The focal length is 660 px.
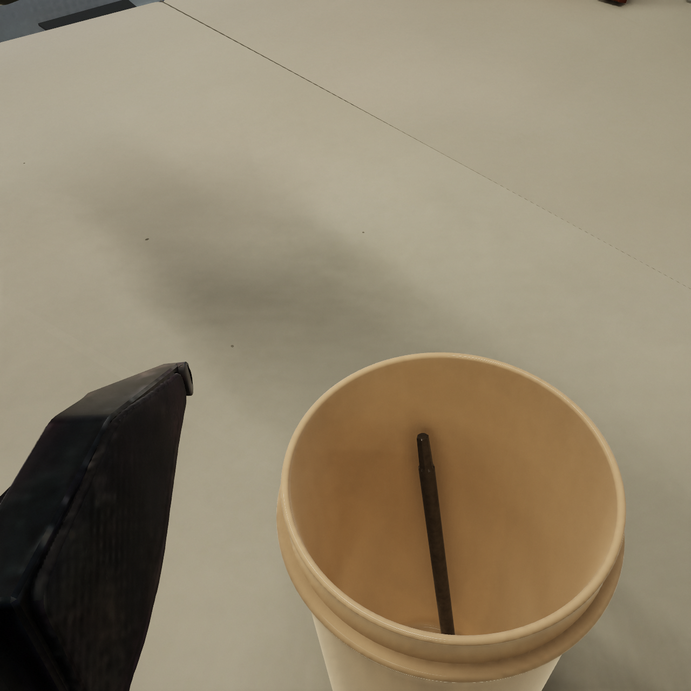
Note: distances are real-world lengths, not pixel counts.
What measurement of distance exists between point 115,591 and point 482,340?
242 mm

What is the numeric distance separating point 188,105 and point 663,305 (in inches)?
13.95

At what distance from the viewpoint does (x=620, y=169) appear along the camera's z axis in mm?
392

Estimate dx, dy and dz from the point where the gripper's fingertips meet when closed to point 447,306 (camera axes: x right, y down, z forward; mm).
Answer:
(33, -20, 208)

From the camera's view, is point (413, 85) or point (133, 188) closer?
point (133, 188)

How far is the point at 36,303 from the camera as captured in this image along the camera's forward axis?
332mm

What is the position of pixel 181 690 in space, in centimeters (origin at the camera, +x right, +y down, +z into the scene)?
(-4.9, 10.4, 19.9)

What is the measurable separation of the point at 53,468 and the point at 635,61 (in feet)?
1.792

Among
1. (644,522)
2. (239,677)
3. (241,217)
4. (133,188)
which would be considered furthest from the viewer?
(133,188)

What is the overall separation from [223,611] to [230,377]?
10.4 cm

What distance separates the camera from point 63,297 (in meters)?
0.334

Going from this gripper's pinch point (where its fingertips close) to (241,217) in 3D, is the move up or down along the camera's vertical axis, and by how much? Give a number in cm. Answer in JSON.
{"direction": "up", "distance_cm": 7.5}

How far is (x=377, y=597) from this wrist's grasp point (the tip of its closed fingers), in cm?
10.8

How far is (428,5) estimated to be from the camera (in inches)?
23.97

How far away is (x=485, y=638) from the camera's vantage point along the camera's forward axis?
89mm

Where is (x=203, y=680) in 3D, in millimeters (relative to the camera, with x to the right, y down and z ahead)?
(-43, 102, 200)

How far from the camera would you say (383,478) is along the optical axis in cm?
15.1

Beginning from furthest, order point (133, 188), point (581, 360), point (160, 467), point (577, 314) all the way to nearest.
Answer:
point (133, 188)
point (577, 314)
point (581, 360)
point (160, 467)

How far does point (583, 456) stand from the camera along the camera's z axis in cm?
11.8

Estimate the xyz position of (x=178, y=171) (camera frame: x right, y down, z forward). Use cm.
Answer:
(-10.5, -11.0, 41.8)

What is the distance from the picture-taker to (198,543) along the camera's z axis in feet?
0.764

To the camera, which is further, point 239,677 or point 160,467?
point 239,677

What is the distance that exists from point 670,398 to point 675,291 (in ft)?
0.231

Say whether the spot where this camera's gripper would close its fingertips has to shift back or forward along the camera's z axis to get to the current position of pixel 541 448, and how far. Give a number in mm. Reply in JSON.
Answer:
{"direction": "forward", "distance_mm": 24}

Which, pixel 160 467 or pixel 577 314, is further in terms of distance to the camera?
pixel 577 314

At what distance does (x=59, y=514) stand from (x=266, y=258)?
0.291 meters

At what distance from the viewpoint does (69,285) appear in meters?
0.341
